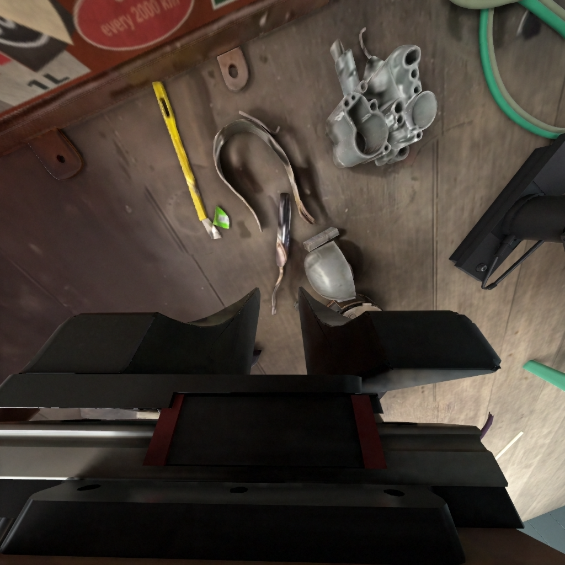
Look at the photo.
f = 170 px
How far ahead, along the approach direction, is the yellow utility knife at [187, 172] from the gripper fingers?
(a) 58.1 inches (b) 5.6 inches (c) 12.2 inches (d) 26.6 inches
(b)
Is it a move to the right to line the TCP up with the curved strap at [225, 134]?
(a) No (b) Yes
(a)
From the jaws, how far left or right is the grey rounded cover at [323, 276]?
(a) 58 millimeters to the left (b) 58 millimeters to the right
(b)
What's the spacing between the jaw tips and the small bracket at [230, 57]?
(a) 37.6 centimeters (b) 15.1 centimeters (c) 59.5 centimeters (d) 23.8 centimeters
(d)
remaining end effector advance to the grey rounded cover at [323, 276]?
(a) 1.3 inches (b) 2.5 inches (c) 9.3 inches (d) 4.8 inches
(b)
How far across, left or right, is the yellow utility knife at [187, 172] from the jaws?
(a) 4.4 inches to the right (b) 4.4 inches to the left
(b)
